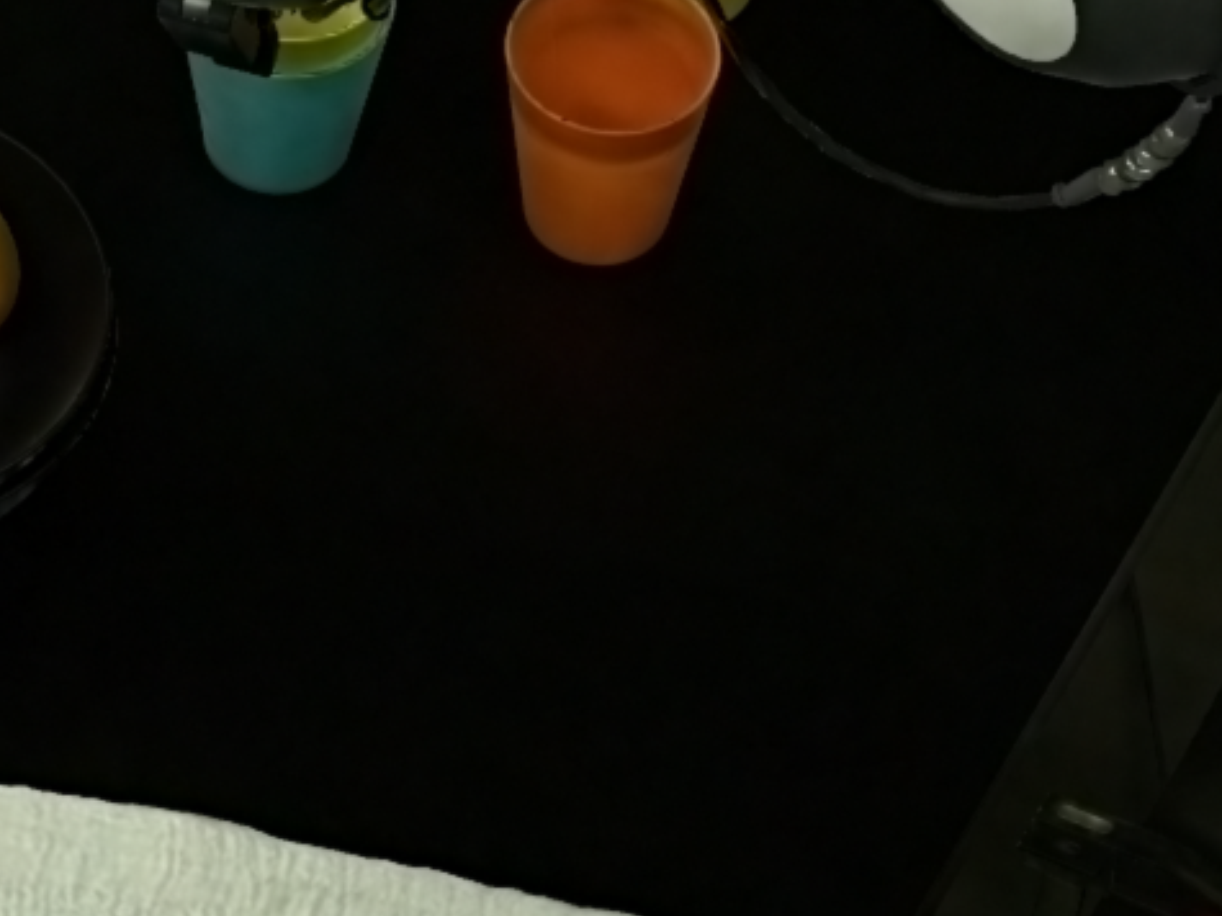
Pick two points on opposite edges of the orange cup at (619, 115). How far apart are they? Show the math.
Physical span ≈ 6.9 cm
Endpoints: (512, 115), (704, 115)
Span in the image = 704 − 512 = 192 px
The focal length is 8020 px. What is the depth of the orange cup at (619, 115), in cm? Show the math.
Depth = focal length × physical span / span in the image = 8020 × 6.9 / 192 = 288.2 cm
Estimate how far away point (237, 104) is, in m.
2.894
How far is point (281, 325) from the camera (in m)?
2.904
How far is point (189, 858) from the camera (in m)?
2.745
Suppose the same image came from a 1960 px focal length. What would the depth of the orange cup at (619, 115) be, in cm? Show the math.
Depth = focal length × physical span / span in the image = 1960 × 6.9 / 192 = 70.4 cm
